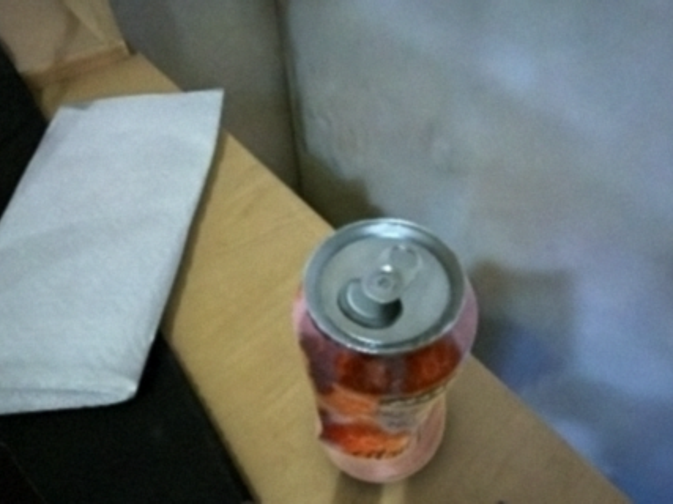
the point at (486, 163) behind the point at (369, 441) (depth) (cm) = 46.9
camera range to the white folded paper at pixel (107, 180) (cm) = 36.5
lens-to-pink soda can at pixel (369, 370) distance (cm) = 14.2
